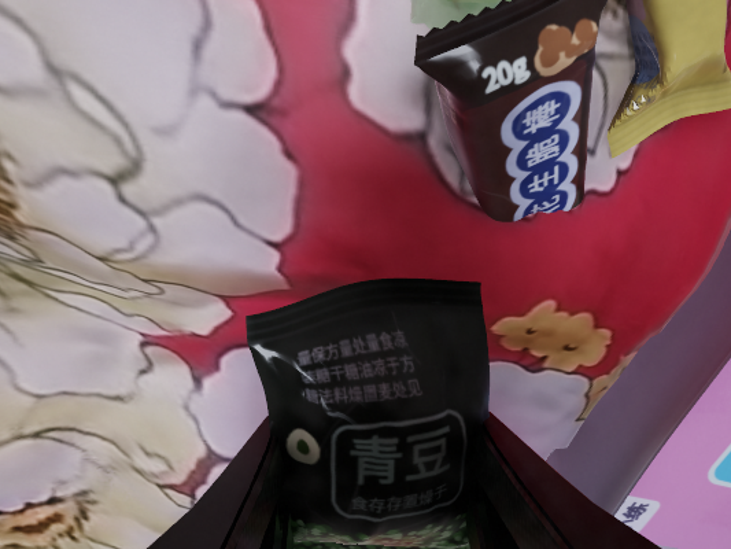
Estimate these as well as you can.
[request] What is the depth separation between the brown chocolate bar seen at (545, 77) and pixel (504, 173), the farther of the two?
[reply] 2.0 cm
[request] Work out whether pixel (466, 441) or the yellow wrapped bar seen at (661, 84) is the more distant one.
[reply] the yellow wrapped bar seen at (661, 84)
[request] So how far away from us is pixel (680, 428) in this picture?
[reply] 19.7 cm
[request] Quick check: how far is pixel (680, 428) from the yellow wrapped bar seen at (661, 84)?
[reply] 14.9 cm
